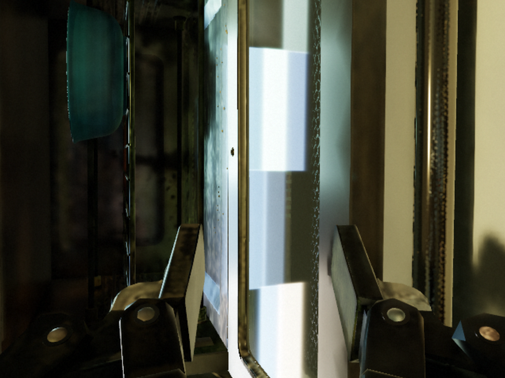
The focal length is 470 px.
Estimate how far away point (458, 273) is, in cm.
22.6
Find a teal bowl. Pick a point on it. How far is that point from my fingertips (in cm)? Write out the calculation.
Where the fingertips would meet: at (266, 245), depth ≈ 15.4 cm
Teal bowl: at (90, 33), depth ≈ 35.5 cm
Ahead = object depth - fingertip depth = 35.5 - 15.4 = 20.1 cm
Right of the fingertips ≈ -12.7 cm
Down from the fingertips ≈ -12.9 cm
Straight-line distance = √(ahead² + right² + down²) = √(20.1² + (-12.7)² + (-12.9)²) = 27.1 cm
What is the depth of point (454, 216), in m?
0.228
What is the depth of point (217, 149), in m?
0.437
